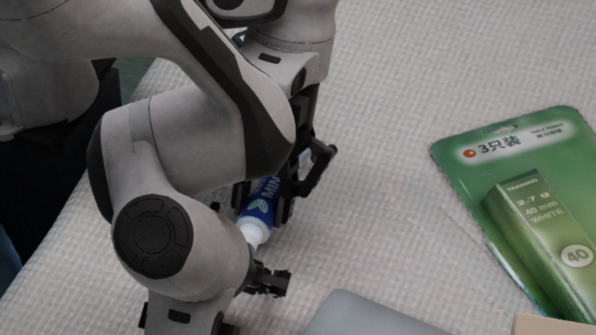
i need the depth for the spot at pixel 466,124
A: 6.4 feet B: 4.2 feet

A

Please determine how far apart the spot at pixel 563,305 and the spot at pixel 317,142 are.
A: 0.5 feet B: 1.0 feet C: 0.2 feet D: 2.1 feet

B

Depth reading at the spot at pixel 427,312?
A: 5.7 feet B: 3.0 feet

A

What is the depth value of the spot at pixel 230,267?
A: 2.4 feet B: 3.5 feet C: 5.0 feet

C

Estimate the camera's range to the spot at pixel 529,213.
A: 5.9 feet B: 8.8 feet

A

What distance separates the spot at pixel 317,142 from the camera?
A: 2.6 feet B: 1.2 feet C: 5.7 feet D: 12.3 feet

C

